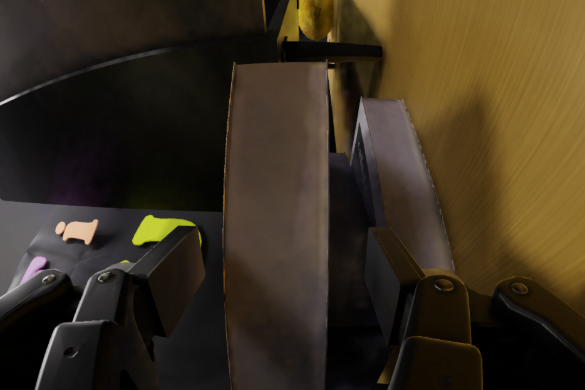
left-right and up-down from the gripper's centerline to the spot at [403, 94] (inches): 4 right, then 3 up
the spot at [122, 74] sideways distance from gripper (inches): 8 left
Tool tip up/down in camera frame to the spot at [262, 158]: up
